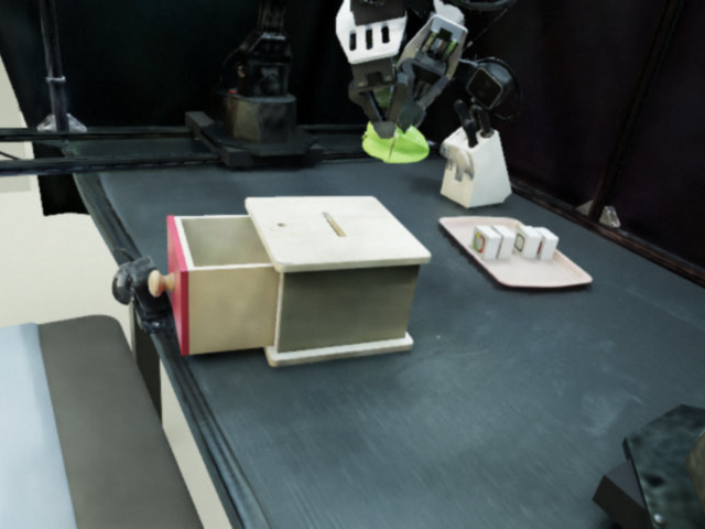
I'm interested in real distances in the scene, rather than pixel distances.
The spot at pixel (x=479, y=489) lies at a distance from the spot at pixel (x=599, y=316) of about 0.354 metres.
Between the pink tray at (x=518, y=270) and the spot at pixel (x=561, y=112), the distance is 0.391 metres.
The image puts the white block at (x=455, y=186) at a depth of 0.969 metres.
